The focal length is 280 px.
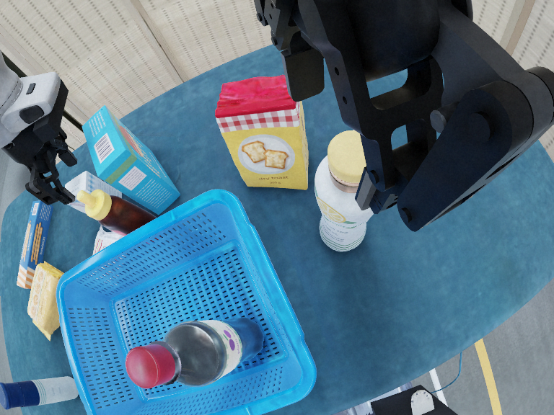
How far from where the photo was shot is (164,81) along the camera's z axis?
3.474ft

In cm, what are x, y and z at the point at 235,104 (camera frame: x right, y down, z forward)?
(-5.1, -12.7, 32.1)

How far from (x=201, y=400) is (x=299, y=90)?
0.381 meters

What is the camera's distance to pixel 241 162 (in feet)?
1.259

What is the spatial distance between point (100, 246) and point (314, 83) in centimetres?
46.7

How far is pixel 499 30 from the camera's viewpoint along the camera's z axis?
510 mm

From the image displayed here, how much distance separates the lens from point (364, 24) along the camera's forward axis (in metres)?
0.053

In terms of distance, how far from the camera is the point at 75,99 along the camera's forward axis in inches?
36.55

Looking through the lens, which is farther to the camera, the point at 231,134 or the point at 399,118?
the point at 231,134

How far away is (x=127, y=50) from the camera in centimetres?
85.2

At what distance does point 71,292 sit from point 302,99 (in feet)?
1.473

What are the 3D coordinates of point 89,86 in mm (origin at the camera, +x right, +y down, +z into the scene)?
(-794, -515, 910)

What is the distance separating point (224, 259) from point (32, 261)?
1.630 ft

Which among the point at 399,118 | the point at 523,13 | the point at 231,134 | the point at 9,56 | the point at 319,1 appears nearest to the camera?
the point at 319,1

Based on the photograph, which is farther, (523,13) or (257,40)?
(257,40)

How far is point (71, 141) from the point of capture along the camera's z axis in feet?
3.618

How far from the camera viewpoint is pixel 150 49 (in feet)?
2.922
